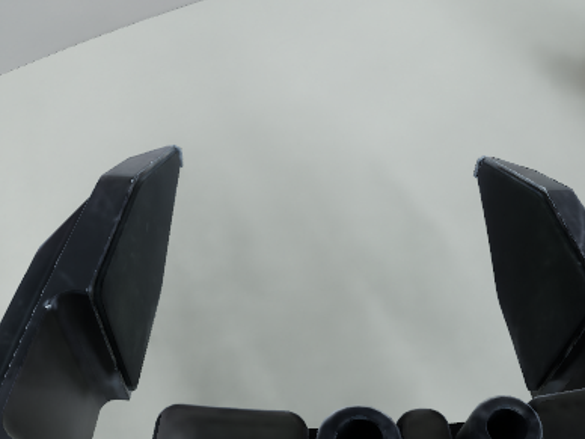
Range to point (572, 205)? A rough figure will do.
~0.08 metres.
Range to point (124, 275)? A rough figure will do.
~0.07 metres.
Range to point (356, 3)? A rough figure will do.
~0.27 metres.
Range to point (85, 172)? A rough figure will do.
~0.21 metres.
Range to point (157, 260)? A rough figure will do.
~0.09 metres.
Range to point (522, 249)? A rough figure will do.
~0.09 metres.
